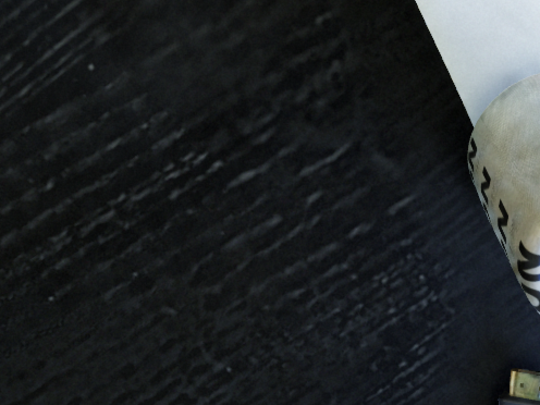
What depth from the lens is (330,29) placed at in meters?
0.295

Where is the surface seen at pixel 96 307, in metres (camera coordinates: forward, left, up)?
(0.307, 0.056, -0.034)

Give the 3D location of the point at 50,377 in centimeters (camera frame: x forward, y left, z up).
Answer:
(31.0, 7.1, -5.7)

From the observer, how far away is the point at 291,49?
0.296 m

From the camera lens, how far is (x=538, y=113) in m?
0.255

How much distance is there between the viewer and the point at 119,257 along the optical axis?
12.00 inches

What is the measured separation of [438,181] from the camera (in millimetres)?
302

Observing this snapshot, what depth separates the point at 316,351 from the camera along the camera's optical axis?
0.310 m

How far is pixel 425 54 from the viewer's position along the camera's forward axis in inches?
11.67

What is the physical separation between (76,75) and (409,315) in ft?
0.424

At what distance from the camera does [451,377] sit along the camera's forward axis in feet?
1.023

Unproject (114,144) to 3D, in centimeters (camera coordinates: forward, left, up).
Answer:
(30.0, 4.8, 1.8)

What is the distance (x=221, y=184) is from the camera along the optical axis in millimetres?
302

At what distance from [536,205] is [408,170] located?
0.081m
